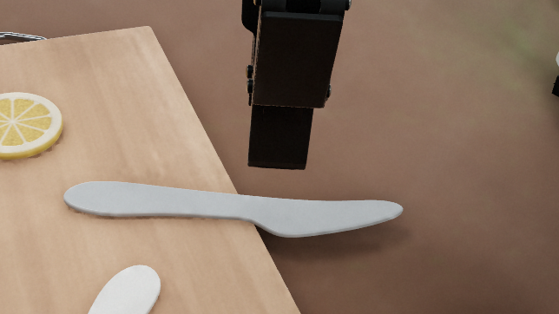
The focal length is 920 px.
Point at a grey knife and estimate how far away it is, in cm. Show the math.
Pixel: (340, 215)
Edges: (63, 199), (381, 222)
Apparent size = sqrt((381 - 63)^2 + (222 - 199)^2) = 319 px
Actual size ≈ 17.0 cm
Depth = focal length * actual size / apparent size = 920 * 17.0 / 319 = 49.0 cm
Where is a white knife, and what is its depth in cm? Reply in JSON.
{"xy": [109, 312], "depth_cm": 43.4}
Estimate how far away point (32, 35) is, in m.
0.664
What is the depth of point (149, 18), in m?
0.688
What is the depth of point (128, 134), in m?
0.550
